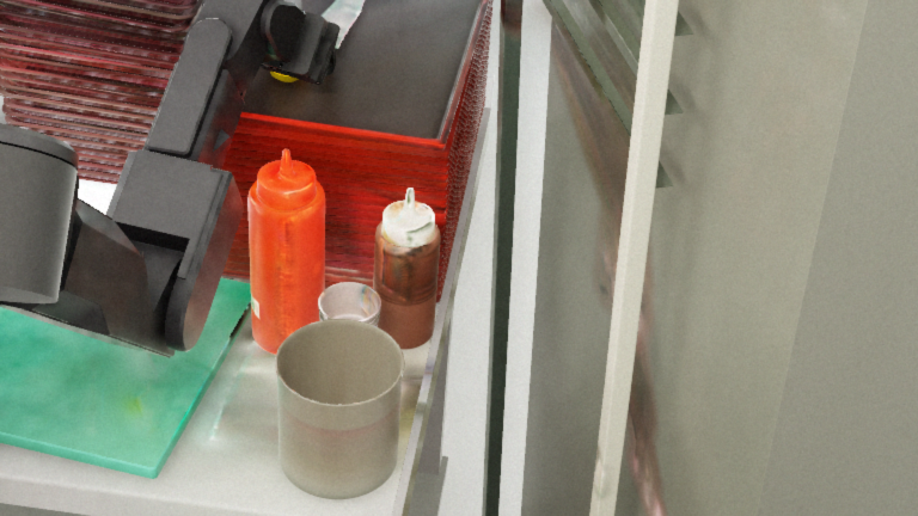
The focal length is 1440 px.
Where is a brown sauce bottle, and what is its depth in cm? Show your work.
Position in the image: (399, 281)
Edge pixels: (374, 266), (438, 270)
Apparent size = sqrt((438 - 374)^2 + (270 - 266)^2) = 64 px
Physical size ≈ 6.8 cm
Depth = focal length * physical size / apparent size = 1440 * 6.8 / 64 = 153.0 cm
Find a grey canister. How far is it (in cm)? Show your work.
Position in the image: (319, 386)
Edge pixels: (340, 319), (340, 498)
Apparent size = 498 - 319 = 179 px
Physical size ≈ 17.4 cm
Depth = focal length * physical size / apparent size = 1440 * 17.4 / 179 = 140.0 cm
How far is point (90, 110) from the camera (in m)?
1.65
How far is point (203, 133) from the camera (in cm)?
135.0
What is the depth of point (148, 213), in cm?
130.6
